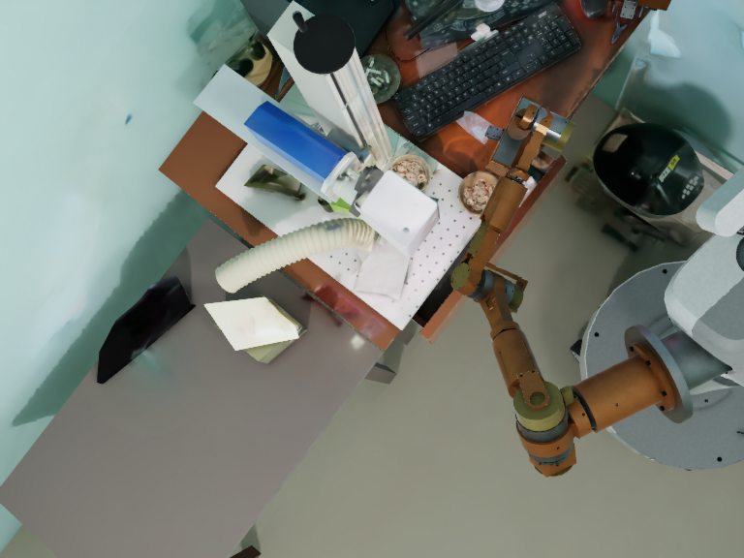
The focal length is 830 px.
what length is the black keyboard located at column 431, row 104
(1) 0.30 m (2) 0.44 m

2

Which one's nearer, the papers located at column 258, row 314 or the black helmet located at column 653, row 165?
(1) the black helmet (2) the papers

2

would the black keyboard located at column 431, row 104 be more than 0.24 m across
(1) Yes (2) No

2

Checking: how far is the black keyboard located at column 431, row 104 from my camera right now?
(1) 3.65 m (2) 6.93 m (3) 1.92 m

3

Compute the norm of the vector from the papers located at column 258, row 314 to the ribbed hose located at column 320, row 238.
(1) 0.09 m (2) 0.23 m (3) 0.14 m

2

